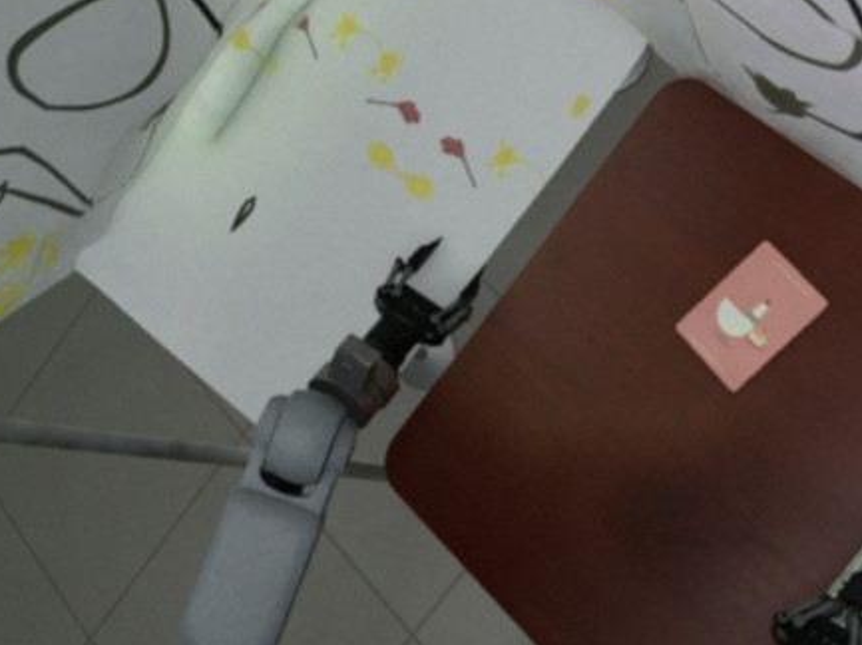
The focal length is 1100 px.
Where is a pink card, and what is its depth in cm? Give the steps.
Position in the image: (781, 291)
Edges: (704, 360), (797, 271)
Size in the image = sqrt((797 - 704)^2 + (360 - 271)^2) = 129 px
True size: about 13.3 cm
Depth = focal length * true size / size in the image = 1100 * 13.3 / 129 = 113.4 cm
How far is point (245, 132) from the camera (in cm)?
132.6
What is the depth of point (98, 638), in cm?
243.6
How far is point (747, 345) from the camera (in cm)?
113.6
